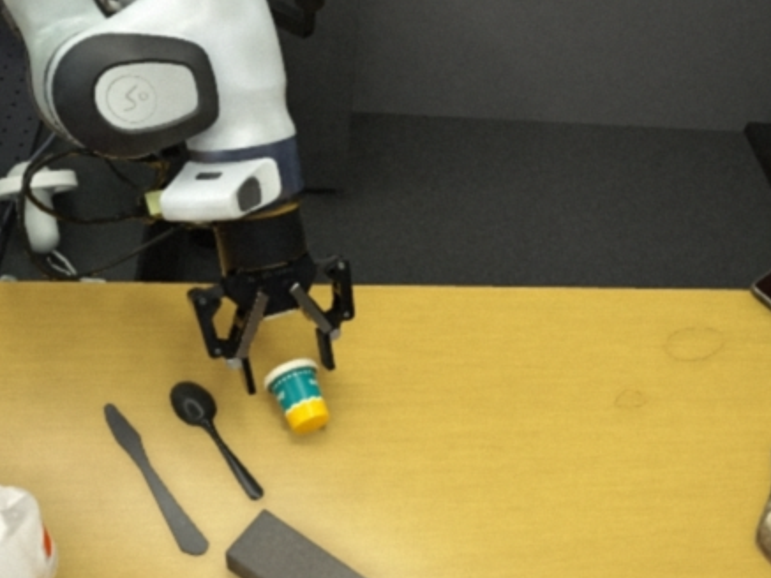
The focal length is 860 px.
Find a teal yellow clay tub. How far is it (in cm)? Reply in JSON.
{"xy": [302, 404], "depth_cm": 79.1}
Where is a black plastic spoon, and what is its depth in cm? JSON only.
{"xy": [193, 397], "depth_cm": 80.5}
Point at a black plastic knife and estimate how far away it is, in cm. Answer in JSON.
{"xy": [179, 526], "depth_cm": 73.5}
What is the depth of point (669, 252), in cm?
255.3
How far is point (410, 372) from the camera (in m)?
0.88
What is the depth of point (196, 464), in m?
0.78
